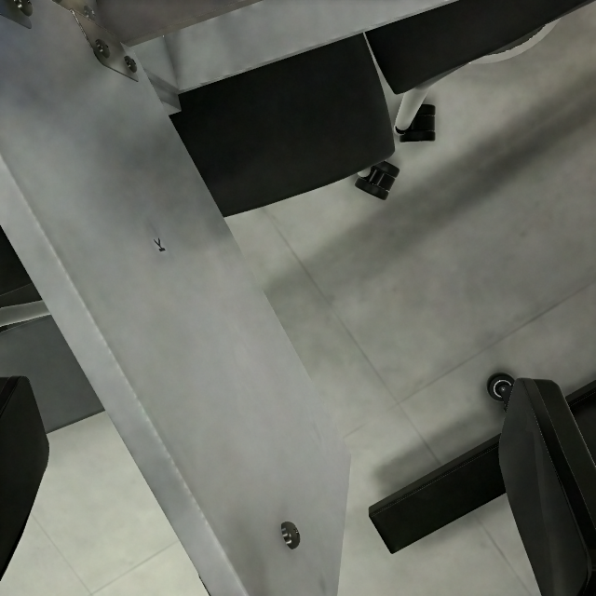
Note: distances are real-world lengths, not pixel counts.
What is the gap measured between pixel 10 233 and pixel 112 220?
4.3 cm

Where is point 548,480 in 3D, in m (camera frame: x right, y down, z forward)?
(0.038, 0.027, 0.097)

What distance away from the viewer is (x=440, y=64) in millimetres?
468

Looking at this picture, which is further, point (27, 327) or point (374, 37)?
point (374, 37)

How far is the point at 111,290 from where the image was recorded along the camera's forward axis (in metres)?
0.17

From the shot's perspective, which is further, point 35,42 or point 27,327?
point 27,327

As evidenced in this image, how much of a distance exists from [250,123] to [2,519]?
15.84 inches

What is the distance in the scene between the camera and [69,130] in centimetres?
19.9

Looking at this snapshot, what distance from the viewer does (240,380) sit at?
9.25 inches

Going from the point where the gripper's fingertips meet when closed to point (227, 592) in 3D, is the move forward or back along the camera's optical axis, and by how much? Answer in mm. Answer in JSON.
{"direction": "forward", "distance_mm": 33}

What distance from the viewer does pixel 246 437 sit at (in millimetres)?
213

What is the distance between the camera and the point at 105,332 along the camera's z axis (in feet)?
0.52

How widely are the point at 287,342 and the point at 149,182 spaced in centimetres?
11.8

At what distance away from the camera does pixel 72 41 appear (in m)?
0.24

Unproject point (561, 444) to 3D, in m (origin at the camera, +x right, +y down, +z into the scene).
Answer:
(0.040, 0.022, 0.098)

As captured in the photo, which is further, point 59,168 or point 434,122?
point 434,122

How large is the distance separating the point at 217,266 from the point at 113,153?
7.1cm

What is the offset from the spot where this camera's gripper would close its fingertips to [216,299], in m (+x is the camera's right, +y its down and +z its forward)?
(-0.028, -0.014, 0.125)

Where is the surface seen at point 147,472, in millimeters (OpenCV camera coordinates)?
(-37, 43, 160)

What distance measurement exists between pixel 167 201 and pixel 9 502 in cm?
16.7

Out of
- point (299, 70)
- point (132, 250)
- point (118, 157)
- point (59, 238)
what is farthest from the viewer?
point (299, 70)

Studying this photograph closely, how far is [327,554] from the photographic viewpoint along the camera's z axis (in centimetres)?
23.1

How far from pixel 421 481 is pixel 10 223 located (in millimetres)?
833

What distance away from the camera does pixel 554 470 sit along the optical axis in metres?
0.10

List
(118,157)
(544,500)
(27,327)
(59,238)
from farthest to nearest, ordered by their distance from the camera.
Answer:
(27,327) > (118,157) > (59,238) > (544,500)

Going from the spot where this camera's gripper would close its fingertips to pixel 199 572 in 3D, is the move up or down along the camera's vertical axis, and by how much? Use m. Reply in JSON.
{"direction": "down", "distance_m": 0.055}

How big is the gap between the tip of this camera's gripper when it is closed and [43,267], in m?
0.07
